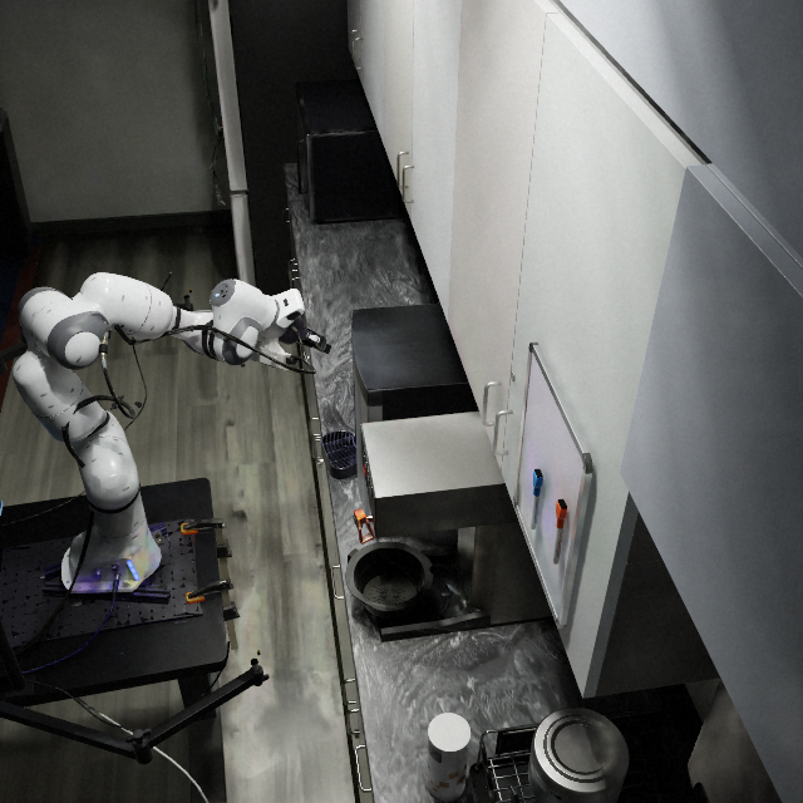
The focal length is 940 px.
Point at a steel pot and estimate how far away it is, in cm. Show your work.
Location: (567, 747)
Opposite edges: (529, 755), (629, 755)
Apparent span = 629 - 529 = 100 px
Actual span ≈ 16.7 cm
Depth = focal length * actual span / apparent span = 940 * 16.7 / 100 = 157.0 cm
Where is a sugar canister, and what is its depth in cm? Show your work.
Location: (444, 771)
Opposite edges: (428, 756), (467, 758)
Apparent span = sqrt((467 - 428)^2 + (758 - 756)^2) = 39 px
Actual span ≈ 7.1 cm
Depth = focal length * actual span / apparent span = 940 * 7.1 / 39 = 171.1 cm
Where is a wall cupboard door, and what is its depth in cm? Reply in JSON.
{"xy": [496, 259], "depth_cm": 164.2}
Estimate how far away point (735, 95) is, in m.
0.79
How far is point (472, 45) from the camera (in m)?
1.65
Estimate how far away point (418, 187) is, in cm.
234.8
